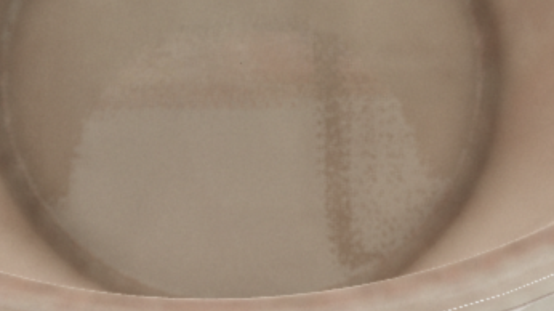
1. What's the depth to the surface at (x=231, y=241)? Give it in cm.
13.2
2. Estimate the distance from the camera to the surface at (x=208, y=154). Give it in cm.
13.5
3. I'd like the distance from the camera to the surface at (x=152, y=294). Give it in cm.
13.0
4. Depth estimate for the surface at (x=327, y=209), please. Give it in cm.
13.4
5. So how far away from us is the surface at (x=431, y=230) in this picture? Give it in cm.
13.3
